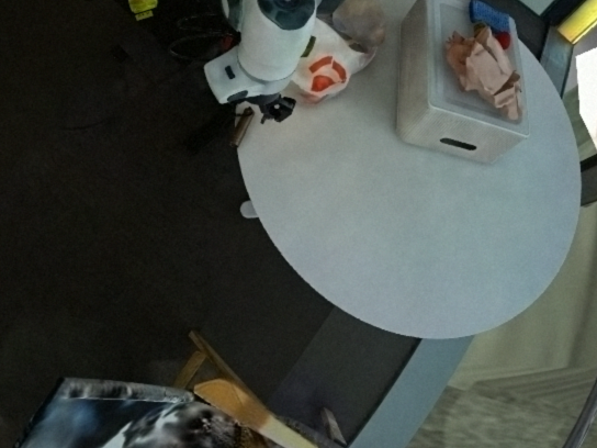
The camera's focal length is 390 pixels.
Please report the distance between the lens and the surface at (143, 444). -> I'd say 92.6 centimeters.
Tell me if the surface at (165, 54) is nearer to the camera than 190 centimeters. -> Yes.
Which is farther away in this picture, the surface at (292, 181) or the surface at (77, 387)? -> That's the surface at (292, 181).
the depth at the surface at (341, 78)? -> Estimated at 80.4 centimeters.
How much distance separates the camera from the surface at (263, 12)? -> Around 37.5 centimeters.
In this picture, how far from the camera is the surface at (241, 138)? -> That's 79.9 centimeters.
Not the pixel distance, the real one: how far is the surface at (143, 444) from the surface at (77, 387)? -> About 54.8 centimeters.
